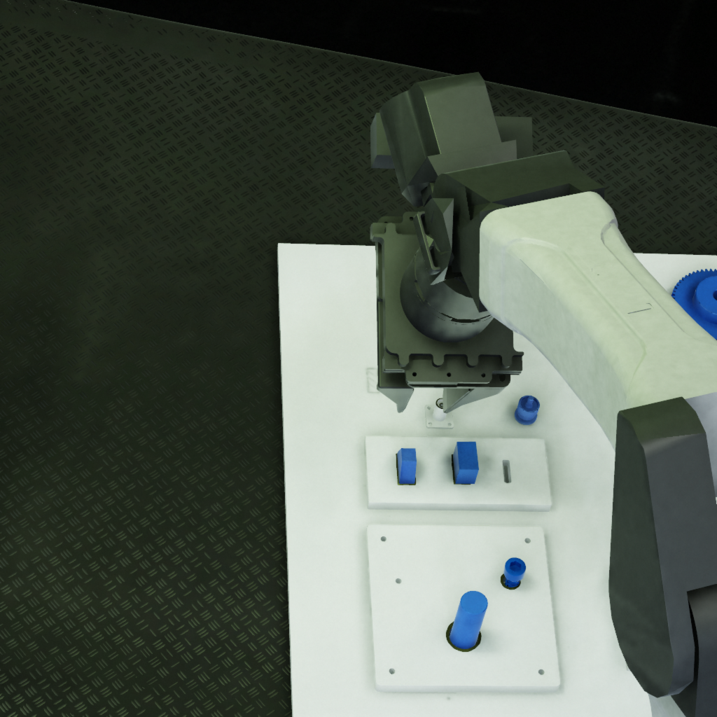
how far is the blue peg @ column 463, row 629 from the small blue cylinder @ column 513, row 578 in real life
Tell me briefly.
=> roughly 0.05 m
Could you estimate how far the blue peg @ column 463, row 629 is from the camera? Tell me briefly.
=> 1.24 m or so.
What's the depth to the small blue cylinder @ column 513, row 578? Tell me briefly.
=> About 1.28 m.
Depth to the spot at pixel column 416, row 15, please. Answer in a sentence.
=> The camera is 2.09 m from the spot at pixel column 416, row 15.
